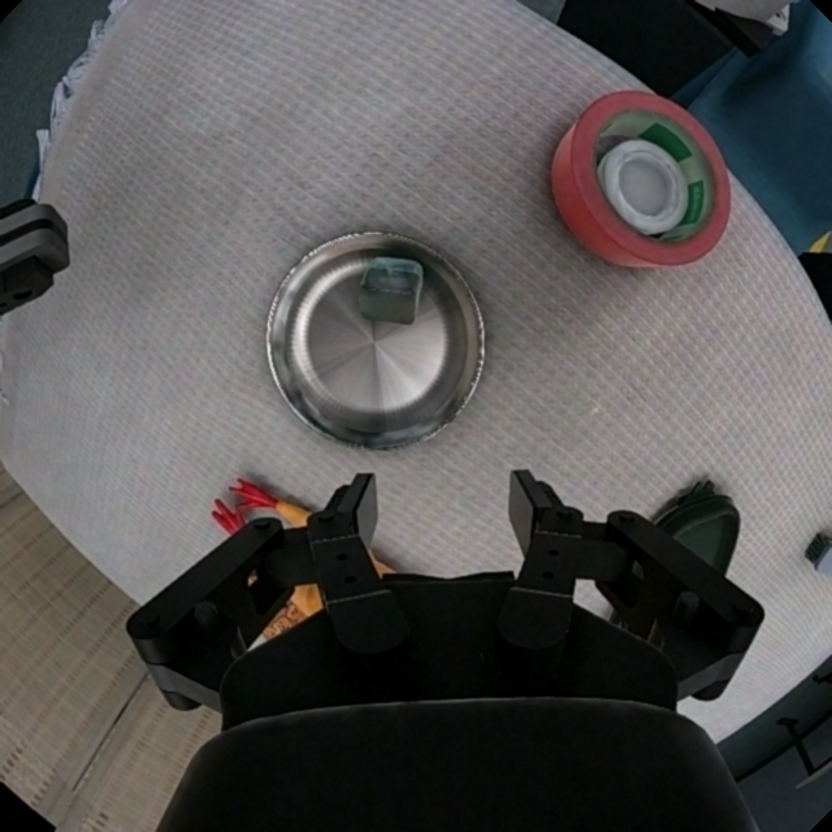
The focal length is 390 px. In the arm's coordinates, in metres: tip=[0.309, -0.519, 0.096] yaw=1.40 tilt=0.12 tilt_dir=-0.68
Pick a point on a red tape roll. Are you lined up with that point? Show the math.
Red tape roll: pixel (702, 221)
Going straight down, the gripper lands at: (448, 418)
Gap right in the picture: about 0.148 m
Gap up in the picture: about 0.126 m
Picture right, in the arm's axes = (cos(yaw), sin(yaw)) = (cos(1.40), sin(1.40)) = (0.170, 0.985)
Picture up, in the arm's axes = (-sin(yaw), cos(yaw)) = (-0.985, 0.170)
Move = gap right * picture right + gap up * picture up = 0.148 * (0.170, 0.985) + 0.126 * (-0.985, 0.170) = (-0.099, 0.167) m
New position = tip + move = (0.309, -0.519) + (-0.099, 0.167) = (0.210, -0.352) m
Length of the move = sqrt((-0.099)^2 + 0.167^2) = 0.194 m
Lined up (within 0.02 m)? 0.194 >= 0.02, so no
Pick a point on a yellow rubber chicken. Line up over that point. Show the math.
Yellow rubber chicken: pixel (235, 520)
Going straight down, the gripper lands at: (448, 418)
Gap right in the picture: about -0.163 m
Gap up in the picture: about -0.081 m
Picture right, in the arm's axes = (cos(yaw), sin(yaw)) = (cos(1.40), sin(1.40)) = (0.170, 0.985)
Picture up, in the arm's axes = (-sin(yaw), cos(yaw)) = (-0.985, 0.170)
Move = gap right * picture right + gap up * picture up = -0.163 * (0.170, 0.985) + (-0.081) * (-0.985, 0.170) = (0.052, -0.174) m
New position = tip + move = (0.309, -0.519) + (0.052, -0.174) = (0.361, -0.693) m
Length of the move = sqrt(0.052^2 + (-0.174)^2) = 0.182 m
Lined up before moving (within 0.02 m)? 0.182 >= 0.02, so no
